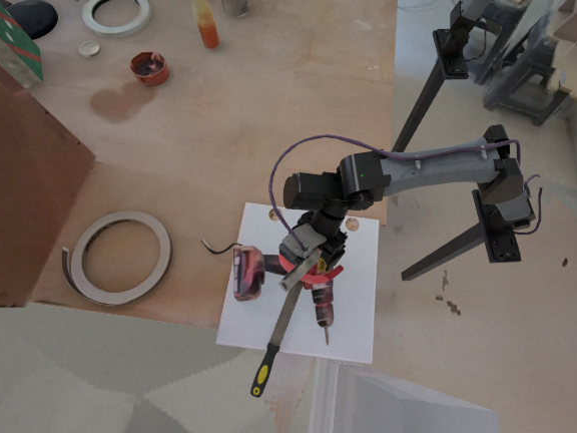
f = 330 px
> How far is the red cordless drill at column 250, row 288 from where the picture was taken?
70.4cm.
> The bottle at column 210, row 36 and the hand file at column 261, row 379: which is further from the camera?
The bottle.
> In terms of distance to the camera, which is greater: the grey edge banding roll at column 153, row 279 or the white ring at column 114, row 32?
The white ring.
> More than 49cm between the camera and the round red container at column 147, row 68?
Yes.
